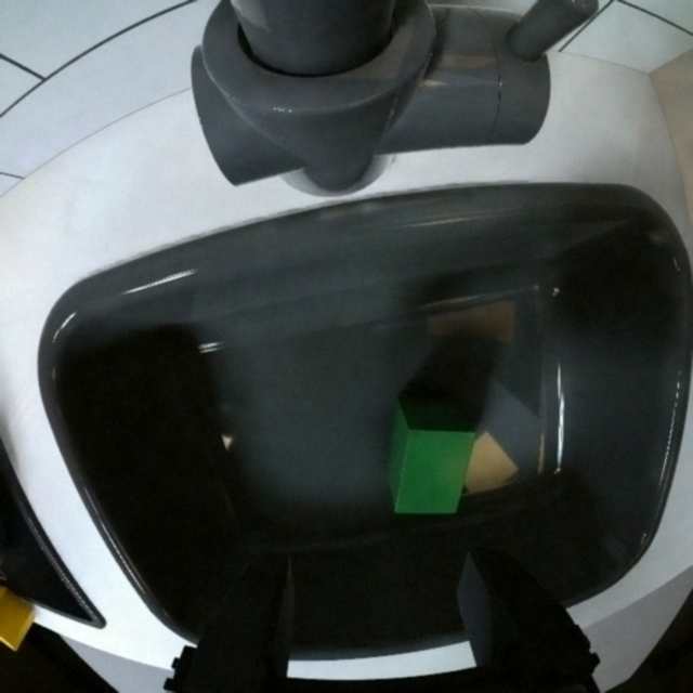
As the crow flies, the green block seen at x=437, y=473 to the spot at pixel x=596, y=439 is 3.4 in.
The spot at pixel x=566, y=299 sits 5.6 in from the camera.
Measured from the camera, the green block seen at x=437, y=473 is 4.9 in away.
The estimated distance from the spot at pixel x=670, y=435 to the spot at pixel x=99, y=642 is 13.5 in.
The spot at pixel x=99, y=642 is at a depth of 5.3 in.
